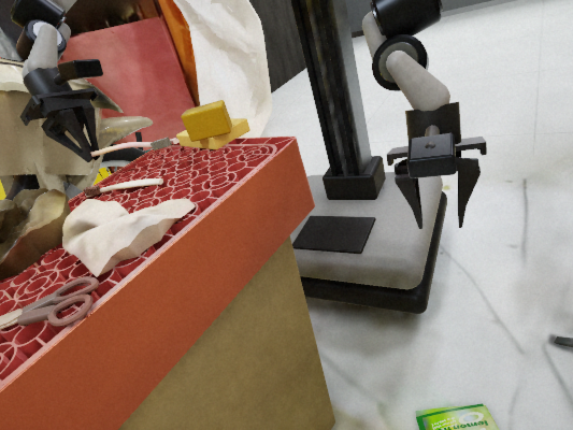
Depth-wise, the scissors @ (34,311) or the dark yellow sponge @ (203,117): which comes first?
That's the scissors.
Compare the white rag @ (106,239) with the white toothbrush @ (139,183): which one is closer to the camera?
The white rag is nearer the lens.
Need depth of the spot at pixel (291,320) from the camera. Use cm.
Its depth is about 61.3 cm.
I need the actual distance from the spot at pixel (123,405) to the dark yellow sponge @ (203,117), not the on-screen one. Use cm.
Close to 38.0 cm.
